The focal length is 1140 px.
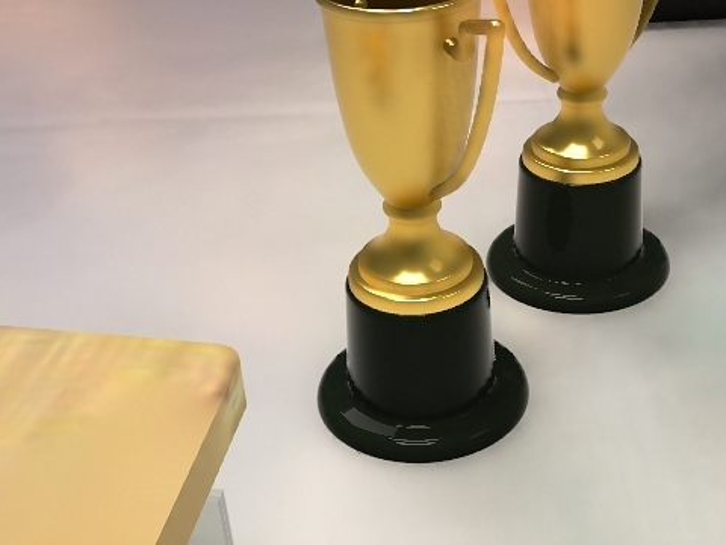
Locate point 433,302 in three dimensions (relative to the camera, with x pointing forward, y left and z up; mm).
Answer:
(230, -14, -6)

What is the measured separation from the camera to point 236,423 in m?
0.18

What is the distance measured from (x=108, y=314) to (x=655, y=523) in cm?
15.0

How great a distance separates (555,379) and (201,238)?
0.12m

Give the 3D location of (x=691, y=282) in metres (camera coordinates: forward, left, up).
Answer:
(0.290, -0.084, -0.003)

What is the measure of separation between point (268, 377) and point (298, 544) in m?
0.06

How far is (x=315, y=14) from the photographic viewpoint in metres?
0.48

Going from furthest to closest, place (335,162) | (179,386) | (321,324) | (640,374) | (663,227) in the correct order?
1. (335,162)
2. (663,227)
3. (321,324)
4. (640,374)
5. (179,386)

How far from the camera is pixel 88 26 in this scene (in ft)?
1.60

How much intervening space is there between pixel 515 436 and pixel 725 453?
0.143 feet

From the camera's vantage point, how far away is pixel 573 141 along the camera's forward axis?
274 mm

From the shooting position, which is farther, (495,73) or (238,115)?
(238,115)

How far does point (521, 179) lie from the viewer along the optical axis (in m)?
0.28

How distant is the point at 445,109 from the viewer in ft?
0.69

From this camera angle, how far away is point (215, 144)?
380 mm

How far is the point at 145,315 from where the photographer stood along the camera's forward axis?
0.971 ft

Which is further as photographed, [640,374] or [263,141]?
[263,141]
